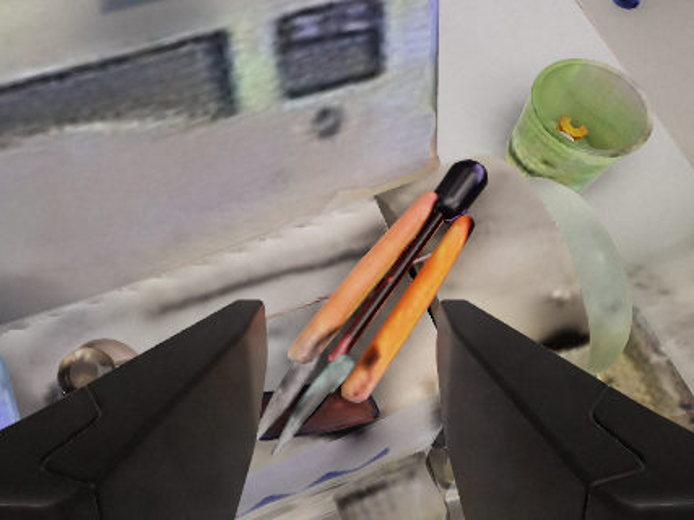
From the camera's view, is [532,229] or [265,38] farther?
[532,229]

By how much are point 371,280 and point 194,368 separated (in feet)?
0.39

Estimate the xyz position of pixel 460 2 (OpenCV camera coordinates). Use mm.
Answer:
(92, -208, 513)

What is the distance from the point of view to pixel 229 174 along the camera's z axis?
0.565ft

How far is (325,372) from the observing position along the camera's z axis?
17.5cm

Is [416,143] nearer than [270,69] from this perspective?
No

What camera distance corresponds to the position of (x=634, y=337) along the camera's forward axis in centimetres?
41.0

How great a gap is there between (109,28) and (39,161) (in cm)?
3.5

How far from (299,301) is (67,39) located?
93mm

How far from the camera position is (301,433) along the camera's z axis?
17.5 cm

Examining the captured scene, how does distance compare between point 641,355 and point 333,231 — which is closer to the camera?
point 333,231

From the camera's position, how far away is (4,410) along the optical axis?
172 mm

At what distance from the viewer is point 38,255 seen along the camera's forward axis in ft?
0.53

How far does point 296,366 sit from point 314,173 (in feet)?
0.18

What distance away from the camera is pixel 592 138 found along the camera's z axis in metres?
0.46

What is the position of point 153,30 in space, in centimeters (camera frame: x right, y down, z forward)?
(-4.5, -5.3, 14.9)

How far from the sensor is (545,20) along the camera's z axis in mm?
510
